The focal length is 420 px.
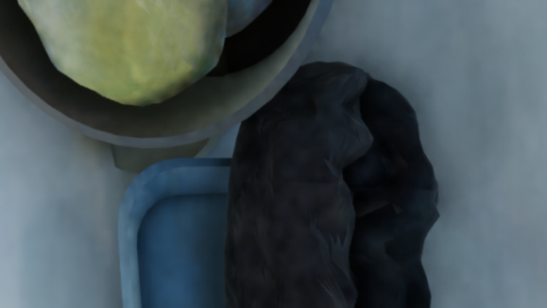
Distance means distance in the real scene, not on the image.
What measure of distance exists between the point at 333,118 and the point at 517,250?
8.7 cm

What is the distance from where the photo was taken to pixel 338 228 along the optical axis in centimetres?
10.8

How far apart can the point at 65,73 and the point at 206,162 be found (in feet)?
0.195

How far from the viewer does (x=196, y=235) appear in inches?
5.90

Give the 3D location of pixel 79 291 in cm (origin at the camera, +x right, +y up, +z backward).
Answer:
(-7.7, -5.5, -15.6)

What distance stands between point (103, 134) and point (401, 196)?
0.251 feet

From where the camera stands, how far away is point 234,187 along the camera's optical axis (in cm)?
12.4

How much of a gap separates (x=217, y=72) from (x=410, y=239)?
0.089 metres

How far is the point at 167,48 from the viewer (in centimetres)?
9.1

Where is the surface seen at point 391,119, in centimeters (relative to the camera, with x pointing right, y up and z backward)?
(3.1, 0.9, -12.5)

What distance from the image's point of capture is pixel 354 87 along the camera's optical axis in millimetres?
117

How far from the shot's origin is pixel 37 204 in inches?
6.04

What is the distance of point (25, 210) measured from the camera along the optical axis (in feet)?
0.492

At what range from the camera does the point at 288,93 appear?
0.122 m

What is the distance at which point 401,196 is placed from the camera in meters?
0.116

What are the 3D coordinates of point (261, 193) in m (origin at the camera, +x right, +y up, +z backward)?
(-0.004, -0.010, -0.113)
